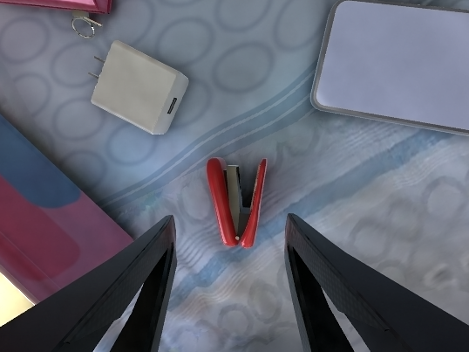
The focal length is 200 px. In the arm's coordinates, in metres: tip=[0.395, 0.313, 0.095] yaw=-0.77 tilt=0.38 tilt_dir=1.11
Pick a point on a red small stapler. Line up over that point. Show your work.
Red small stapler: pixel (228, 184)
Where the gripper would land: (237, 197)
Error right in the image ≈ -0.006 m
Error up in the image ≈ 0.009 m
Image right, in the arm's axes = (cos(yaw), sin(yaw)) = (cos(-0.77), sin(-0.77)) = (0.718, -0.696)
Image up, in the arm's axes = (-sin(yaw), cos(yaw)) = (0.696, 0.718)
Move = error right × image right + error up × image up = -0.006 × (0.718, -0.696) + 0.009 × (0.696, 0.718) = (0.002, 0.011) m
Target = tip + move = (0.395, 0.313) + (0.002, 0.011) = (0.397, 0.324) m
Length of the move = √(0.002² + 0.011²) = 0.011 m
Lined up before the move (within 0.02 m)? 0.011 < 0.02, so yes
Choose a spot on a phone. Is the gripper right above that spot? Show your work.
Phone: pixel (361, 42)
Where the gripper would land: (237, 197)
Error right in the image ≈ 0.084 m
Error up in the image ≈ 0.106 m
Image right, in the arm's axes = (cos(yaw), sin(yaw)) = (cos(-0.77), sin(-0.77)) = (0.718, -0.696)
Image up, in the arm's axes = (-sin(yaw), cos(yaw)) = (0.696, 0.718)
Move = error right × image right + error up × image up = 0.084 × (0.718, -0.696) + 0.106 × (0.696, 0.718) = (0.134, 0.018) m
Target = tip + move = (0.395, 0.313) + (0.134, 0.018) = (0.529, 0.331) m
Length of the move = √(0.134² + 0.018²) = 0.135 m
Lined up (within 0.02 m)? 0.135 ≥ 0.02, so no
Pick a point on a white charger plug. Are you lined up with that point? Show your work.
White charger plug: pixel (141, 95)
Where the gripper would land: (237, 197)
Error right in the image ≈ -0.065 m
Error up in the image ≈ 0.070 m
Image right, in the arm's axes = (cos(yaw), sin(yaw)) = (cos(-0.77), sin(-0.77)) = (0.718, -0.696)
Image up, in the arm's axes = (-sin(yaw), cos(yaw)) = (0.696, 0.718)
Move = error right × image right + error up × image up = -0.065 × (0.718, -0.696) + 0.070 × (0.696, 0.718) = (0.002, 0.096) m
Target = tip + move = (0.395, 0.313) + (0.002, 0.096) = (0.397, 0.409) m
Length of the move = √(0.002² + 0.096²) = 0.096 m
Lined up (within 0.02 m)? 0.096 ≥ 0.02, so no
